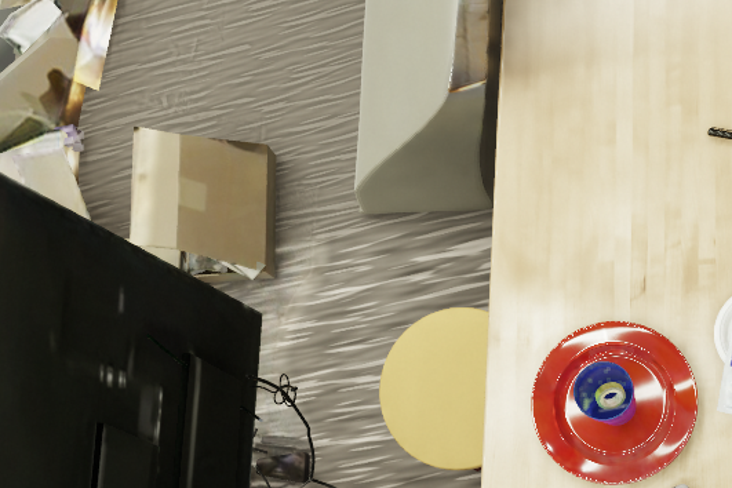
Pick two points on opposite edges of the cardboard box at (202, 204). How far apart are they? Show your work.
Physical size ≈ 38.0 cm
Endpoints: (131, 203), (275, 207)
Apparent size = √((275 − 131)² + (207 − 203)²) = 144 px
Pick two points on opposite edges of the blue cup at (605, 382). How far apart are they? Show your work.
Physical size ≈ 9.6 cm
Endpoints: (605, 361), (605, 423)
Apparent size = 423 − 361 = 62 px
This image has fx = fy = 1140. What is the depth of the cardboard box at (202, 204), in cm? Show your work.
Depth = focal length × physical size / apparent size = 1140 × 38.0 / 144 = 300.8 cm
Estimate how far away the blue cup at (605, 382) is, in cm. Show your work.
Depth = focal length × physical size / apparent size = 1140 × 9.6 / 62 = 176.5 cm
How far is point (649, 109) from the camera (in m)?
1.89
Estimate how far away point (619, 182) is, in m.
1.88
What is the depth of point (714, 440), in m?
1.76
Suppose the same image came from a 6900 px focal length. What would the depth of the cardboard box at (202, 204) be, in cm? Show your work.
Depth = focal length × physical size / apparent size = 6900 × 38.0 / 144 = 1820.8 cm
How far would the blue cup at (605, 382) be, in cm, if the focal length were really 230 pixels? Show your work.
Depth = focal length × physical size / apparent size = 230 × 9.6 / 62 = 35.6 cm
